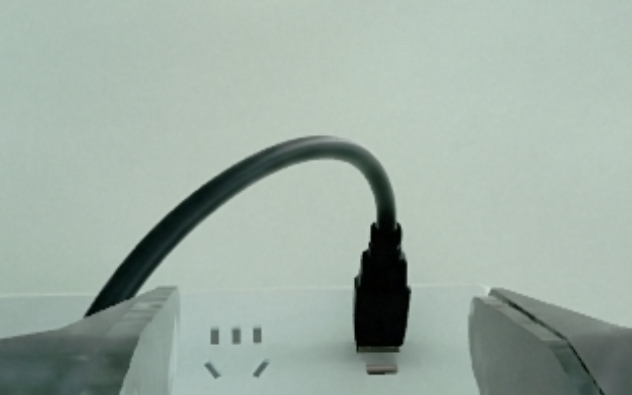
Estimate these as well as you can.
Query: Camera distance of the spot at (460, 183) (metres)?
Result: Looks like 0.420 metres.
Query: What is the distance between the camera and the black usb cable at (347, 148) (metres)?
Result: Roughly 0.267 metres.
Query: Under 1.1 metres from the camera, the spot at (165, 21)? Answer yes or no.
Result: yes
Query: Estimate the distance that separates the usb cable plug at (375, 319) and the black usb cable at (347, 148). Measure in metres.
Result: Roughly 0.082 metres in a straight line.
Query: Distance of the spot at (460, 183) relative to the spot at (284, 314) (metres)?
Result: roughly 0.097 metres
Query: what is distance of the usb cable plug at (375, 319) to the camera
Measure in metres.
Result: Roughly 0.334 metres.
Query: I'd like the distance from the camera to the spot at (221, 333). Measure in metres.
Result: Close to 0.349 metres.
